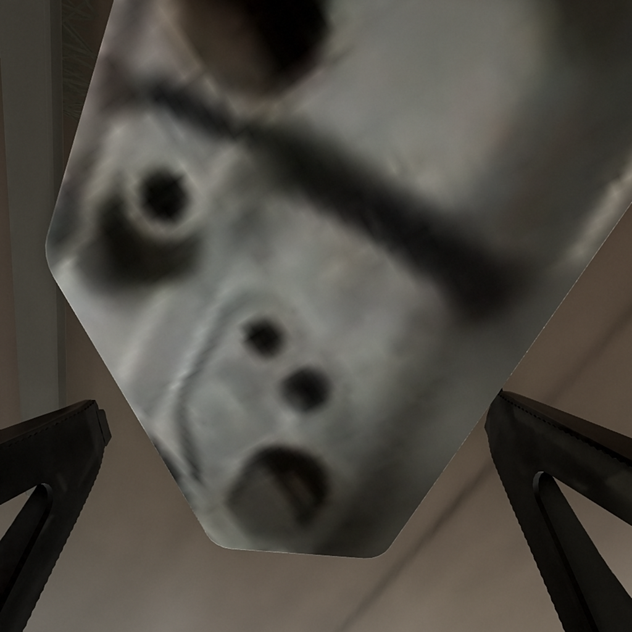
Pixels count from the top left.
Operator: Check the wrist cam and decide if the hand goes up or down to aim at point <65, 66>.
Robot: up
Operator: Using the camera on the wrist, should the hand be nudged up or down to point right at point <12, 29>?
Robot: up
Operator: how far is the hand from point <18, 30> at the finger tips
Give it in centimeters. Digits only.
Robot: 9.9
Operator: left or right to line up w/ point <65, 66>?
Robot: left
